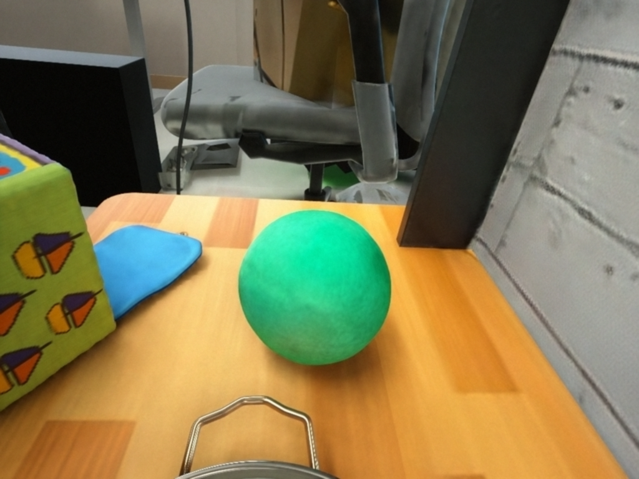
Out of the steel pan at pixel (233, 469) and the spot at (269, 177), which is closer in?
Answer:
steel pan at pixel (233, 469)
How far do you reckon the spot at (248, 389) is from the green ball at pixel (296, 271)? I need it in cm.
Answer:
5.6
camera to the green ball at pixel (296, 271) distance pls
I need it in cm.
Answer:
12.5
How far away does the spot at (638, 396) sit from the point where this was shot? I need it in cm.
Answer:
12.8
